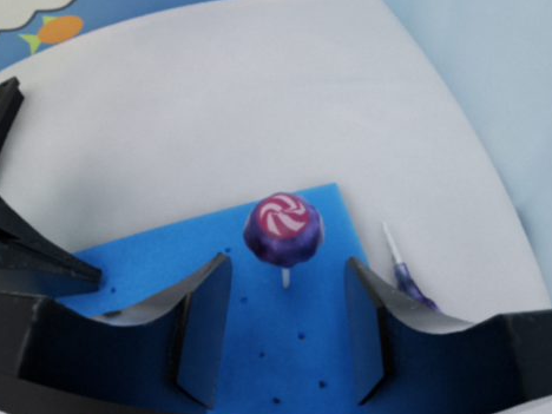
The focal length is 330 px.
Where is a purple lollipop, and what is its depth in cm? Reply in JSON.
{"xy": [283, 218], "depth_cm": 10.8}
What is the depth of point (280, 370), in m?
0.150
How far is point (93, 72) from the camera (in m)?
0.274
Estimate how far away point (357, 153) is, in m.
0.221
